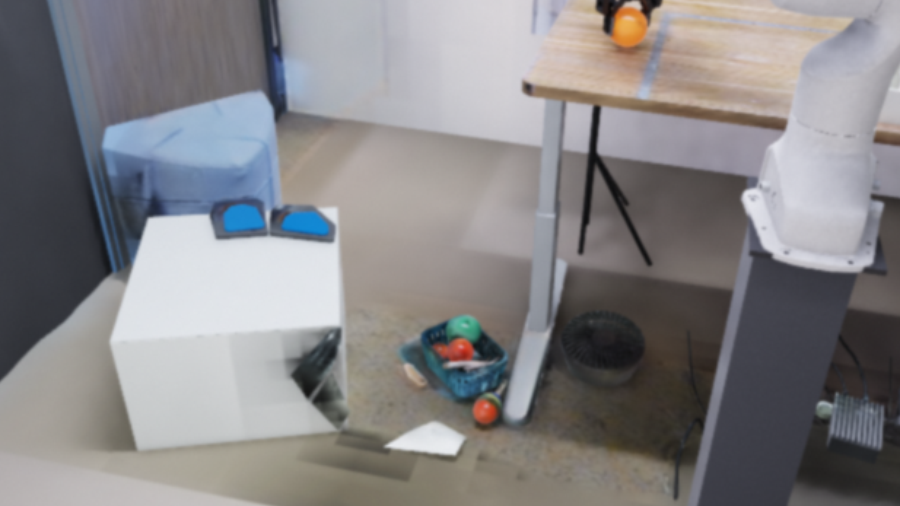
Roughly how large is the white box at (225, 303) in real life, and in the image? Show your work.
Physical span: about 59.4 cm
Endpoints: (218, 199), (236, 441)
Span in the image = sqrt((236 - 218)^2 + (441 - 199)^2) = 243 px
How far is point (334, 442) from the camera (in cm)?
200.7
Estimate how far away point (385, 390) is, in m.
2.157
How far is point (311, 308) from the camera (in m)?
1.913
